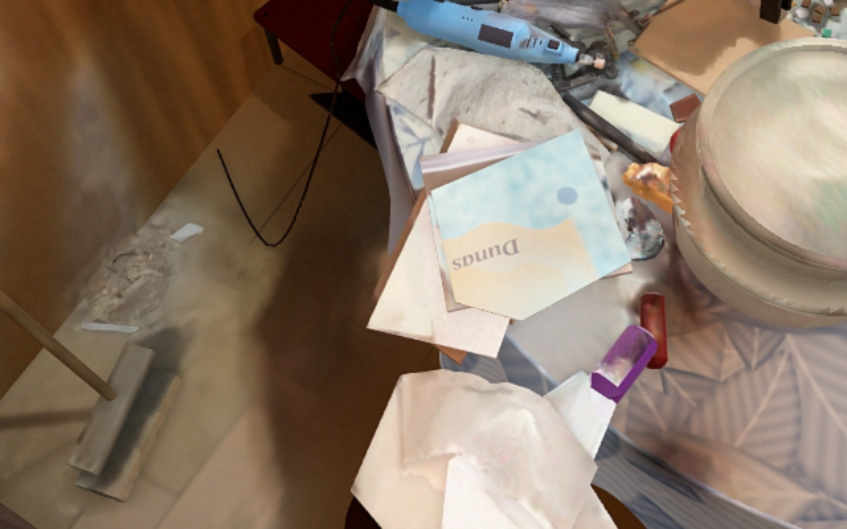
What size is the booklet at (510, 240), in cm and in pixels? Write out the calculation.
Physical size ≈ 16.6 cm
Opposite edges: (447, 267), (607, 200)
Size in pixels = √((607 - 447)² + (267 - 200)²) = 173 px
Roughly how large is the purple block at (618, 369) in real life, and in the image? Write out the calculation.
Physical size ≈ 7.1 cm
Opposite edges: (599, 394), (648, 331)
Size in pixels = √((648 - 599)² + (394 - 331)²) = 80 px
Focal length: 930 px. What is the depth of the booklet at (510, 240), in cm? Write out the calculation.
Distance from the camera = focal length × physical size / size in pixels = 930 × 16.6 / 173 = 89.2 cm
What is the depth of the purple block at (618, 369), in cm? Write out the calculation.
Distance from the camera = focal length × physical size / size in pixels = 930 × 7.1 / 80 = 82.5 cm
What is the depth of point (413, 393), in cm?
85.1
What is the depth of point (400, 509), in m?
0.811
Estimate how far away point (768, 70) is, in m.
0.827
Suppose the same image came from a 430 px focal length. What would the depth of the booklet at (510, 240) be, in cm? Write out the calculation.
Distance from the camera = focal length × physical size / size in pixels = 430 × 16.6 / 173 = 41.3 cm
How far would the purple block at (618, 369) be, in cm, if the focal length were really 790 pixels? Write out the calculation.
Distance from the camera = focal length × physical size / size in pixels = 790 × 7.1 / 80 = 70.1 cm
